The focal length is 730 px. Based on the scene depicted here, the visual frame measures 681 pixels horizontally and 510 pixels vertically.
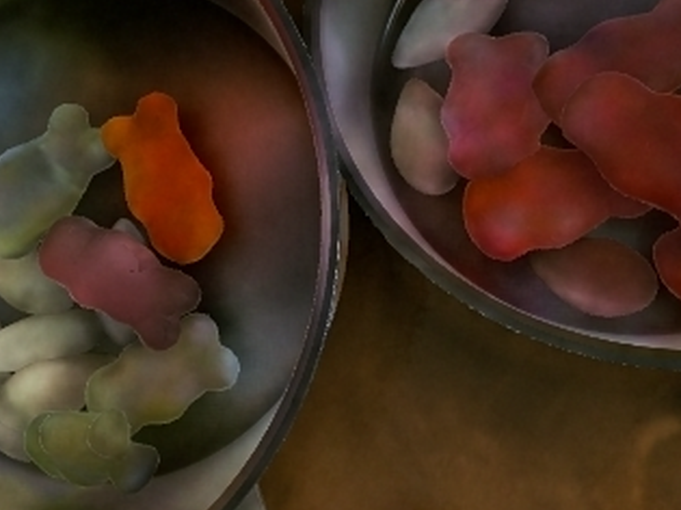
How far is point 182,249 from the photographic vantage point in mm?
102

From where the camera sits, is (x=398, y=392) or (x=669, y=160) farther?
(x=398, y=392)

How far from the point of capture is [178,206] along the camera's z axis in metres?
0.102

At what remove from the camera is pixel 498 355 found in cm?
10.5

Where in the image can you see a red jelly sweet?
[636,122]

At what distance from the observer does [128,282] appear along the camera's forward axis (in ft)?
0.323

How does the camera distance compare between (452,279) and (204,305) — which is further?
(204,305)

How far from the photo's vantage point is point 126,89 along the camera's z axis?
0.111m

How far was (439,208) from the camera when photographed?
10.7 centimetres

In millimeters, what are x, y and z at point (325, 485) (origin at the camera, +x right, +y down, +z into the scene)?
(-3, 33, 108)

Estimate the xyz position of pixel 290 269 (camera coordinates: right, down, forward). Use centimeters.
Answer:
(-0.8, 0.2, 10.9)

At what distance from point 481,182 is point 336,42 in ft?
0.089

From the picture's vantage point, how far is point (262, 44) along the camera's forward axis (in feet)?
0.353

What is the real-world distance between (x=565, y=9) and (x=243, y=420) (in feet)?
0.250

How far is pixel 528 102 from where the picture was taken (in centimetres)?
9.7

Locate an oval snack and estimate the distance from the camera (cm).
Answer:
(617, 290), 9.7 cm

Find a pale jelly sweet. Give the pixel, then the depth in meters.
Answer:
(176, 379), 0.103 meters

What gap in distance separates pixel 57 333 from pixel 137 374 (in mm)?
16

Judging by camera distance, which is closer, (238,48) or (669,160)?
(669,160)

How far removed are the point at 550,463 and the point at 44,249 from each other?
75 mm
